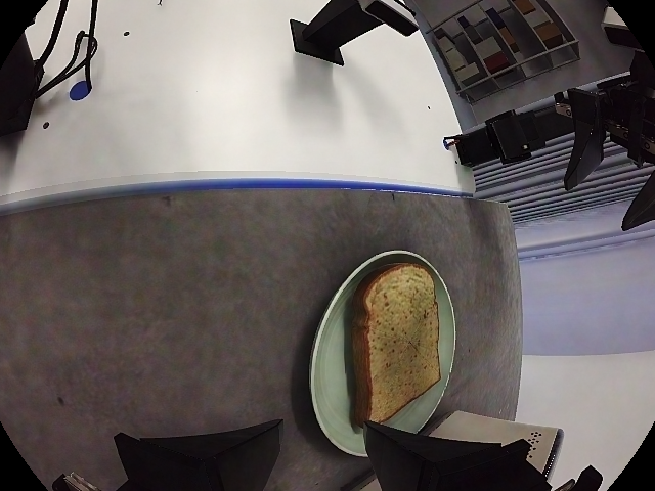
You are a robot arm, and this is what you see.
1. How far do you have to raise or lower the gripper, in its own frame, to point straight at the bread slice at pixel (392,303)?
[1] 6cm up
[2] 6cm down
[1] 6cm up
2. If we only count the gripper's forward direction, how far is the spot at pixel (483,435) from the fingertips?
[1] 21cm
[2] 10cm
[3] 43cm
[4] 5cm
[2] 10cm
3. What is the depth value of the spot at pixel (272,392)?
[1] 23cm
[2] 33cm
[3] 16cm
[3] 16cm
4. Could you tell me how far to the left or right the bread slice is from the fingers?
[1] 6cm to the right
[2] 6cm to the left
[1] 6cm to the right
